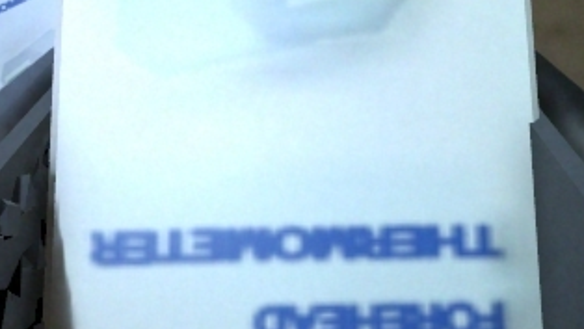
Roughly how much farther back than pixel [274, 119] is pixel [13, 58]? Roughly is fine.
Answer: Roughly 20 cm.
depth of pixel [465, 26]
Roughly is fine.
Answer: Roughly 7 cm.
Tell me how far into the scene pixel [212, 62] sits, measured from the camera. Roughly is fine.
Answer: Roughly 7 cm.
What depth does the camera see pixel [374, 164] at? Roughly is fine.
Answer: Roughly 6 cm.
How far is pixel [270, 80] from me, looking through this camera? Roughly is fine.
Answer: Roughly 7 cm.
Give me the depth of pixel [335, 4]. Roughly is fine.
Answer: Roughly 7 cm.
